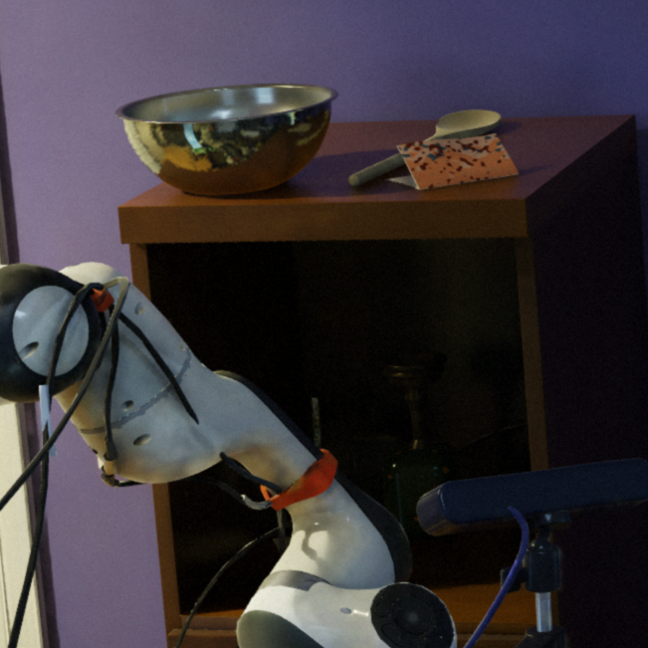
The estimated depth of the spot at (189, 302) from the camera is 10.0 feet.
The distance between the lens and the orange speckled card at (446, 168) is 9.6 feet.
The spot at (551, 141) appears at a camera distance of 10.1 feet.
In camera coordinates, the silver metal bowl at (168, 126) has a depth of 9.5 feet.
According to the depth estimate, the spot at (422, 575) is 10.2 feet from the camera.
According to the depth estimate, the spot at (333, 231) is 9.5 feet from the camera.
